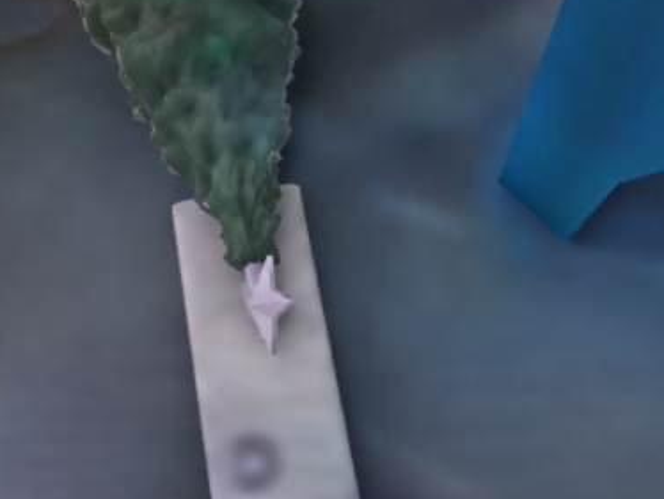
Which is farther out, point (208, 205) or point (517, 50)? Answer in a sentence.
It would be point (517, 50).

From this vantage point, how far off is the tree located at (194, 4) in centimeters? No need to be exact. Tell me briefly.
53 cm or so.

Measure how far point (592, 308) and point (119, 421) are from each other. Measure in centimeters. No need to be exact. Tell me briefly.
18 cm

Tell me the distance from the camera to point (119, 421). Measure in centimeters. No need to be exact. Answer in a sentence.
The depth is 52 cm.

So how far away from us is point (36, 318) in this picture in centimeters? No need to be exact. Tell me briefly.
54 cm or so.

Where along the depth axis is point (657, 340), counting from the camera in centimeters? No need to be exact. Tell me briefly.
53 cm or so.

